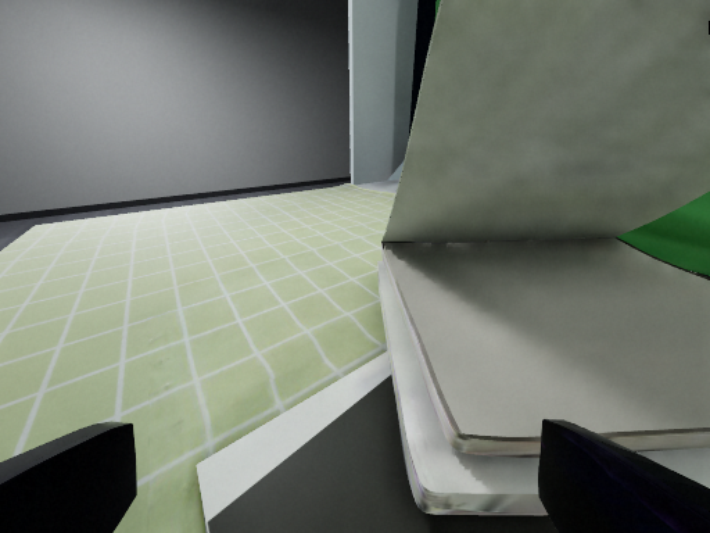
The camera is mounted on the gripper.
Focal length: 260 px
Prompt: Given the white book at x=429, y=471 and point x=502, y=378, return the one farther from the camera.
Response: It's point x=502, y=378.

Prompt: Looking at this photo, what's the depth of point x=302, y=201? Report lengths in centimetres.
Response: I'd say 58.3cm.

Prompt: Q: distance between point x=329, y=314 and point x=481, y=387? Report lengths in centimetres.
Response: Estimated: 13.8cm.

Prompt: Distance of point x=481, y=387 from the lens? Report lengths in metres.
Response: About 0.112m from the camera.

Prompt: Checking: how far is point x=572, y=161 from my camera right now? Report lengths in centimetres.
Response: It's about 16.3cm away.

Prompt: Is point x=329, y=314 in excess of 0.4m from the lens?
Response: No.

